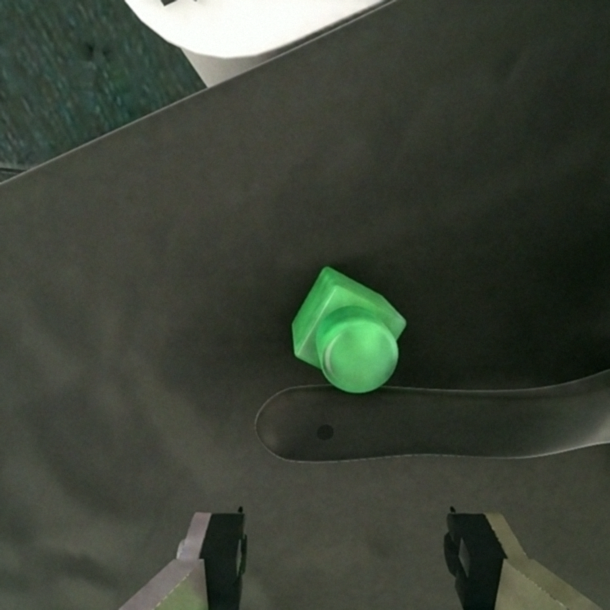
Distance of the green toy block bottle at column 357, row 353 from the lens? 13.3cm.
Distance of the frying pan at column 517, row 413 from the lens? 15.3cm.
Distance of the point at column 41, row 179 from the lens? 16.6cm.
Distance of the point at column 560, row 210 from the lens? 18.1cm.
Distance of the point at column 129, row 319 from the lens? 18.2cm.
